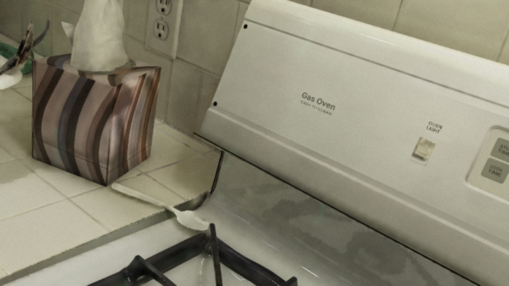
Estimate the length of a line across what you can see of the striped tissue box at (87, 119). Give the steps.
Physical span: about 14.9 cm
Edge pixels: (31, 114), (153, 125)
Span in pixels = sqrt((153 - 31)^2 + (125 - 114)^2) = 122 px
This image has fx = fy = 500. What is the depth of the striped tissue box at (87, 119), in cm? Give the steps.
Distance from the camera = focal length * physical span / span in pixels = 500 * 14.9 / 122 = 61.1 cm
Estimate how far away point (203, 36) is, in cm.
72.0
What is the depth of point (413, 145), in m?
0.434
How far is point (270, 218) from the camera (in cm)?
59.2
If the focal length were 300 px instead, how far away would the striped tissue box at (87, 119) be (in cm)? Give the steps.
Distance from the camera = focal length * physical span / span in pixels = 300 * 14.9 / 122 = 36.6 cm
